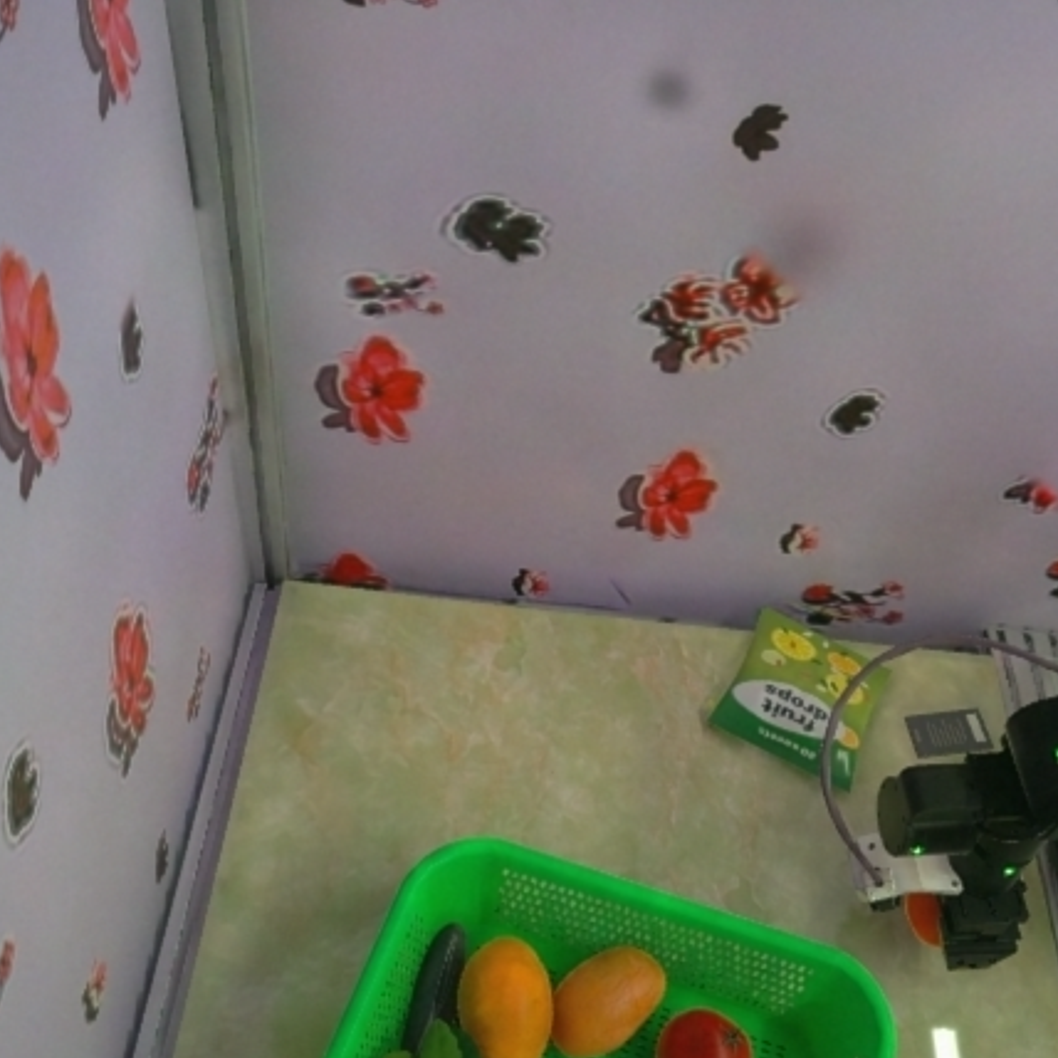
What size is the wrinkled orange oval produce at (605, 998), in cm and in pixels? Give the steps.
Physical size ~ 9.3 cm
Edges: (557, 1047), (649, 955)
Size in pixels = sqrt((649 - 557)**2 + (1047 - 955)**2) = 130 px
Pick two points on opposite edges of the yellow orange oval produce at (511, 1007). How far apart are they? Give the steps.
Physical size ~ 6.7 cm
Edges: (457, 1007), (550, 1007)
Size in pixels = 550 - 457 = 93 px
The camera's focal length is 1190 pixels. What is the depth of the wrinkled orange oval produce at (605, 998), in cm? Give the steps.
Depth = focal length * physical size / size in pixels = 1190 * 9.3 / 130 = 85.1 cm
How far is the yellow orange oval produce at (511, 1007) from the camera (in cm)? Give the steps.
Depth = focal length * physical size / size in pixels = 1190 * 6.7 / 93 = 85.7 cm
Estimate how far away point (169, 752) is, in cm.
89.5
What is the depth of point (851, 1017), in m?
0.88
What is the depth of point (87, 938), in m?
0.74
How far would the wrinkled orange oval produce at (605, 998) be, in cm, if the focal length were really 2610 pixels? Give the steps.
Depth = focal length * physical size / size in pixels = 2610 * 9.3 / 130 = 186.7 cm
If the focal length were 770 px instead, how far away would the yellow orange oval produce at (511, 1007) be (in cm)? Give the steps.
Depth = focal length * physical size / size in pixels = 770 * 6.7 / 93 = 55.5 cm
